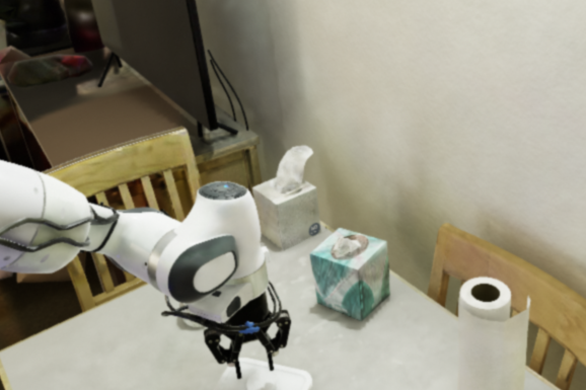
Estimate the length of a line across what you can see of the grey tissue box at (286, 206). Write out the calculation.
Physical size: about 20.6 cm
Edge pixels: (281, 160), (291, 246)
Size in pixels = sqrt((291 - 281)^2 + (246 - 160)^2) = 87 px
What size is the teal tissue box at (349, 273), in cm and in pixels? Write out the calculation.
Physical size: about 17.5 cm
Edge pixels: (348, 230), (351, 316)
Size in pixels = sqrt((351 - 348)^2 + (316 - 230)^2) = 86 px
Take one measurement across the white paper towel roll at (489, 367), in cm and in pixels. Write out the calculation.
Physical size: about 9.5 cm
Edge pixels: (458, 367), (525, 368)
Size in pixels = sqrt((525 - 458)^2 + (368 - 367)^2) = 67 px
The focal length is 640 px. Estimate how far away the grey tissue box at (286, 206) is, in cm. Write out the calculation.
Distance from the camera = focal length * physical size / size in pixels = 640 * 20.6 / 87 = 151.5 cm
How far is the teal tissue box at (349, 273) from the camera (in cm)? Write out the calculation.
Distance from the camera = focal length * physical size / size in pixels = 640 * 17.5 / 86 = 130.2 cm
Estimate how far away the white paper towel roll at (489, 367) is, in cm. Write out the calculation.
Distance from the camera = focal length * physical size / size in pixels = 640 * 9.5 / 67 = 90.7 cm
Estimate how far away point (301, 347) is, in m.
1.230
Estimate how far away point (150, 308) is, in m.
1.361
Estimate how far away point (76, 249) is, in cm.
70.7
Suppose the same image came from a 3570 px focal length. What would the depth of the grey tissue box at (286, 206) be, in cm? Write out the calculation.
Distance from the camera = focal length * physical size / size in pixels = 3570 * 20.6 / 87 = 845.3 cm
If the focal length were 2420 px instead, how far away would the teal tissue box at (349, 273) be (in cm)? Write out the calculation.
Distance from the camera = focal length * physical size / size in pixels = 2420 * 17.5 / 86 = 492.4 cm
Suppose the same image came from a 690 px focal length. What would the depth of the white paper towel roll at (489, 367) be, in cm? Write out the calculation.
Distance from the camera = focal length * physical size / size in pixels = 690 * 9.5 / 67 = 97.8 cm
